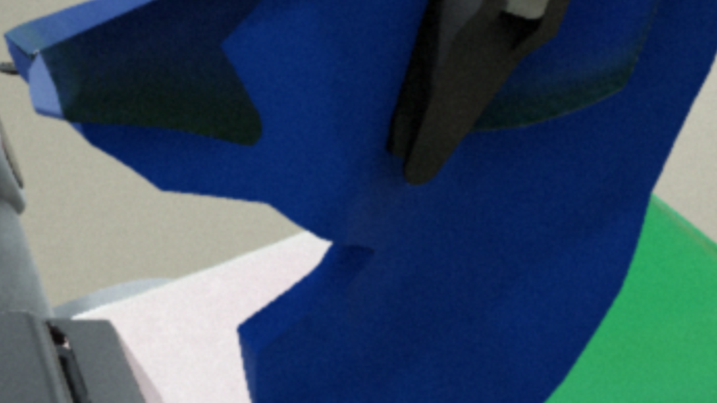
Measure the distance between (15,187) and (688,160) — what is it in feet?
3.85

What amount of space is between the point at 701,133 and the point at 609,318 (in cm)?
162.1

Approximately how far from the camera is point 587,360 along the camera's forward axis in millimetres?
451

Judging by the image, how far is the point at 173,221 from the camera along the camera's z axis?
83.81 inches

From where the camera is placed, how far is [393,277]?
254 mm

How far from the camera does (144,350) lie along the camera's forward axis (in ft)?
1.58

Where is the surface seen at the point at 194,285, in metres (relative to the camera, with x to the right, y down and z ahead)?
(-0.075, 0.039, 0.521)

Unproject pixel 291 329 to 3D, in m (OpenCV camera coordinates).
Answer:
(-0.014, 0.026, 0.233)

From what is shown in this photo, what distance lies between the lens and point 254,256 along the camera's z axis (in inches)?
21.14

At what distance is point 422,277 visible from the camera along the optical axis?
26.4cm

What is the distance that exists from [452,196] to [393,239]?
0.84 inches

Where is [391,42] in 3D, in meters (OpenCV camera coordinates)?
(0.006, -0.028, 0.209)

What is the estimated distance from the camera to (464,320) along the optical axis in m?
0.28

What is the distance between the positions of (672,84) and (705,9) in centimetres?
1.9

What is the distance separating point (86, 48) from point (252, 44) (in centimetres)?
3.0

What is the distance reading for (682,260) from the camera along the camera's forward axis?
0.49 meters

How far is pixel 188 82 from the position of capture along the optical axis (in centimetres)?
18.5

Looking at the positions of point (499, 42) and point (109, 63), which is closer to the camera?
point (109, 63)

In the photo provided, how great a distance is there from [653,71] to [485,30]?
0.09m
